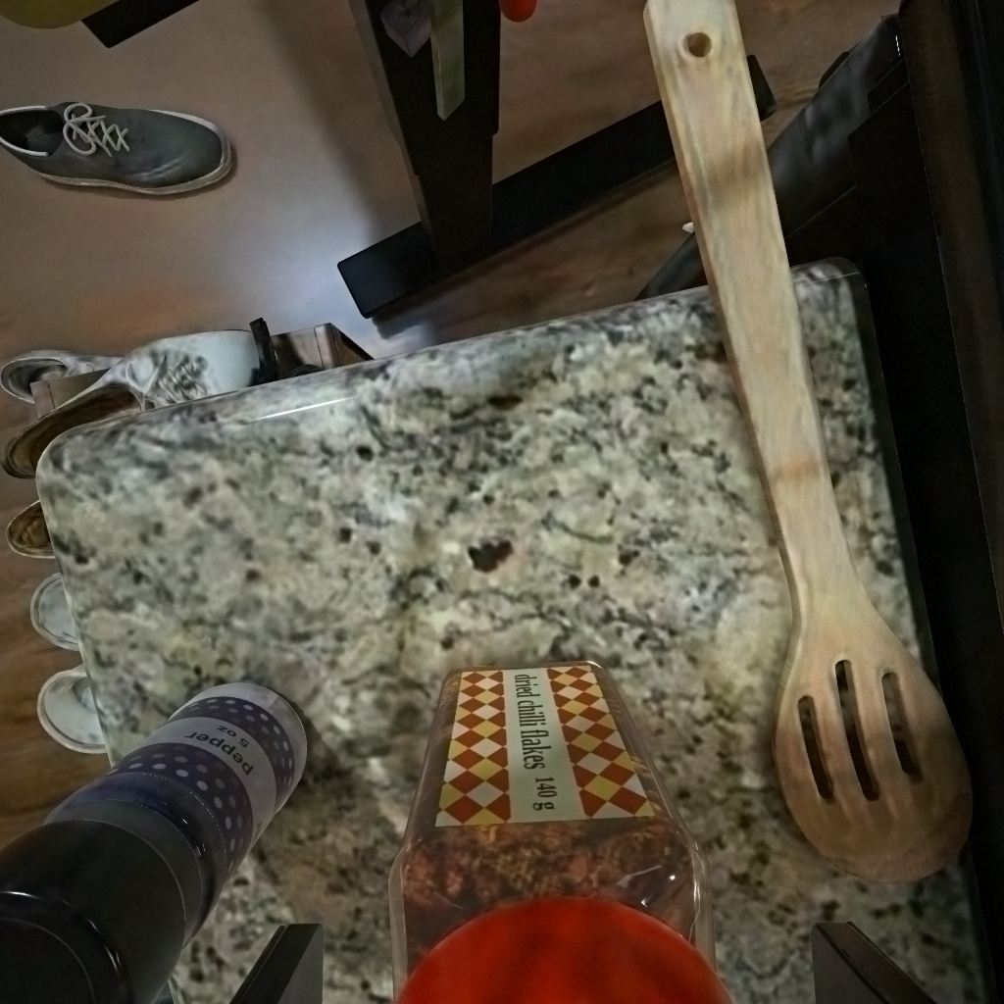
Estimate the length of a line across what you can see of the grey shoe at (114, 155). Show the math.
True span ≈ 11.3 cm
Endpoints: (111, 187), (119, 108)
Span in pixels = sqrt((119 - 111)^2 + (187 - 108)^2) = 79 px
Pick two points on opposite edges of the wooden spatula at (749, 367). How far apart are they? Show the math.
True span ≈ 29.2 cm
Endpoints: (643, 18), (905, 881)
Span in pixels = sqrt((905 - 643)^2 + (881 - 18)^2) = 902 px
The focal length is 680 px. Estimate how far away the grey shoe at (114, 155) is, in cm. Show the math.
Depth = focal length * true span / span in pixels = 680 * 11.3 / 79 = 97.3 cm
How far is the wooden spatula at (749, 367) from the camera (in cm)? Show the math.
Depth = focal length * true span / span in pixels = 680 * 29.2 / 902 = 22.0 cm
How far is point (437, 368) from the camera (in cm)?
22.4
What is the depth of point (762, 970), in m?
0.238
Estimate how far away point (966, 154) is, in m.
0.169
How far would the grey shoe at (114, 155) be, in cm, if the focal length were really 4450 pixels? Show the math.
Depth = focal length * true span / span in pixels = 4450 * 11.3 / 79 = 636.5 cm
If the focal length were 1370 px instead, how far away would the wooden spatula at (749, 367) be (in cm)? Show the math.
Depth = focal length * true span / span in pixels = 1370 * 29.2 / 902 = 44.4 cm
